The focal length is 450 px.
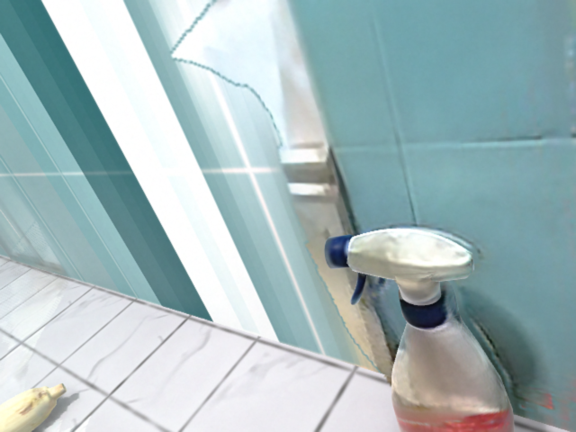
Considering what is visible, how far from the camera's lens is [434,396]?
32.4cm

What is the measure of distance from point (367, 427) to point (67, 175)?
0.54 metres

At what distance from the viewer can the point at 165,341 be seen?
656mm

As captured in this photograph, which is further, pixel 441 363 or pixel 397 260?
pixel 441 363

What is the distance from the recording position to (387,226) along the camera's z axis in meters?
0.36

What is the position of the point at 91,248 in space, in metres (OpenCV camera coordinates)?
(-0.343, 0.057, 0.780)

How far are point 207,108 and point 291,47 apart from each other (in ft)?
0.38

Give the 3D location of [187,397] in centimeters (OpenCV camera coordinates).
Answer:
(-12.3, 22.1, 54.6)

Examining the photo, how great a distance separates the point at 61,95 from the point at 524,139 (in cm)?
50.9

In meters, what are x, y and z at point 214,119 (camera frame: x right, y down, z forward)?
(-0.067, -0.088, 0.407)

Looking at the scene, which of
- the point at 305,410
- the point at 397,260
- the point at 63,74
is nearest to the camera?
the point at 397,260

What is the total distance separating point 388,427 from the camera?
1.404 feet

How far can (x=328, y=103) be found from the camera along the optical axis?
0.33 metres

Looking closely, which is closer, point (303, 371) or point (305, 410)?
point (305, 410)

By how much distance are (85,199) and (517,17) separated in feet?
2.03

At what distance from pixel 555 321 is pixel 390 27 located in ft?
0.77

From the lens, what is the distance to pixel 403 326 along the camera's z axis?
418mm

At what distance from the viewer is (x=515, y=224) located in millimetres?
296

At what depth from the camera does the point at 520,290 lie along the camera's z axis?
32.2 cm

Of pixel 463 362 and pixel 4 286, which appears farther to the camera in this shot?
pixel 4 286

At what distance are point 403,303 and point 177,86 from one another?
0.901 feet

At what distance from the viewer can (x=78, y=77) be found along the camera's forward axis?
498 mm

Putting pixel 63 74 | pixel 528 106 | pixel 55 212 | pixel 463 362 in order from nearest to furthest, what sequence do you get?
pixel 528 106, pixel 463 362, pixel 63 74, pixel 55 212
